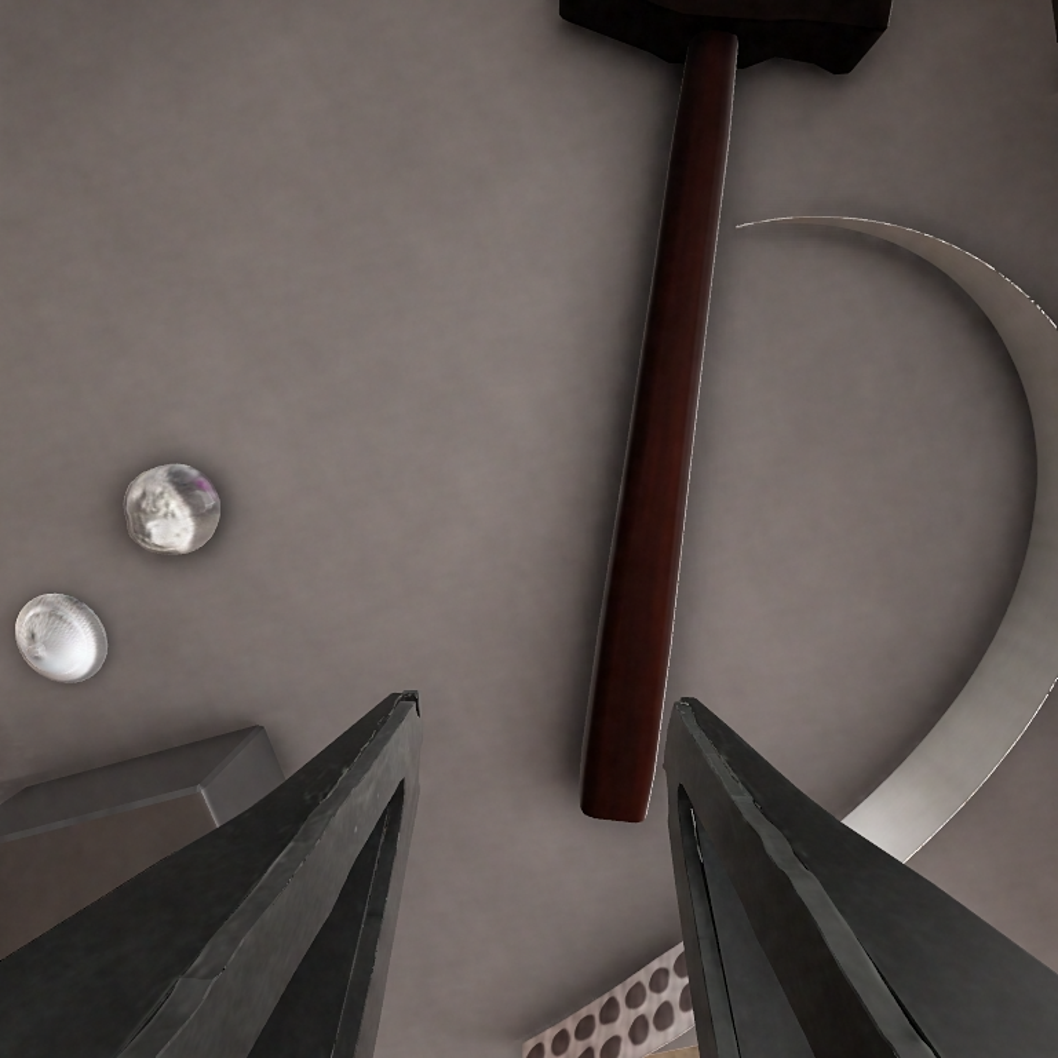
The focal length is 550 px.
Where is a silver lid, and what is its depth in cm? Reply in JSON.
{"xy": [61, 634], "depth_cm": 17.2}
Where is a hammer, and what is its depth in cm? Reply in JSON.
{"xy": [648, 466], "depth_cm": 14.5}
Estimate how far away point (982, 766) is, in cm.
15.0
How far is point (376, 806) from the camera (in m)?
0.073
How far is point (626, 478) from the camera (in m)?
0.149
